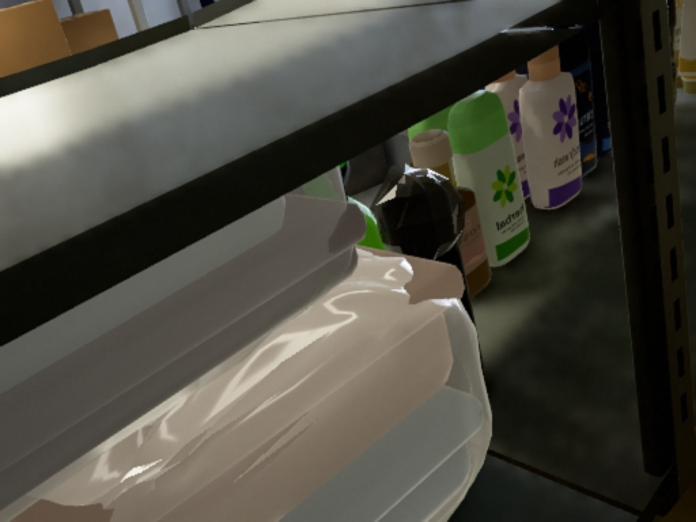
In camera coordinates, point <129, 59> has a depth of 18.7 in.
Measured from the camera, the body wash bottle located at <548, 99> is 28.4 in away.
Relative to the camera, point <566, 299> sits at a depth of 24.7 in.
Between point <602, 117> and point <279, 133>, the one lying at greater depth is point <602, 117>.
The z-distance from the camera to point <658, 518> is 32.3 in.
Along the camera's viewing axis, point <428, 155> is 24.2 in out.
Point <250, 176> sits 9.7 in from the camera.
